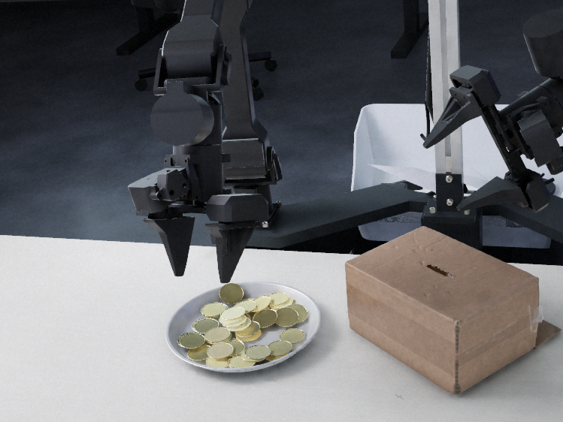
> Determine whether the spot at <37, 318> is positioned farther from the camera than the brown cardboard box at <491, 301>.
Yes
> Please tell me the depth of the spot at <72, 256> as seen from the camera. Give it in millimetres.
1523mm
> i need the depth for the spot at <270, 387>
Give it in millimetres.
1179mm
> In this picture, how far from the camera is the spot at <452, 281> (millimetres)?
1152mm
> Based on this photo, what's the distance between the brown cardboard box at <491, 301> and the spot at <452, 281> (millimetres)?
63mm
> Length of the straight line joining the spot at <195, 174> and the spot at <37, 318> (millimetres)?
408mm
